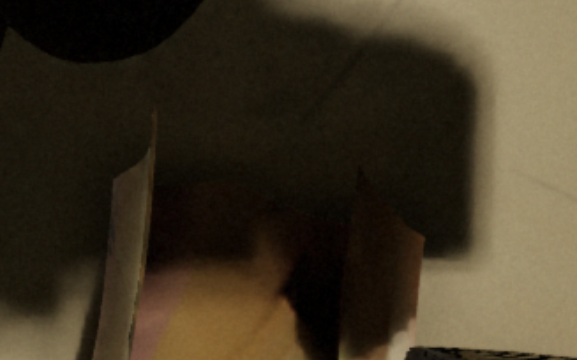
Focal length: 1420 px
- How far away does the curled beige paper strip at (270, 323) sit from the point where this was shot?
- 8.3 in.
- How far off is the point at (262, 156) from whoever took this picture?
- 8.2 in.
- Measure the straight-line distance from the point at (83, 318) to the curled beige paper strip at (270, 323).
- 1.1 in.
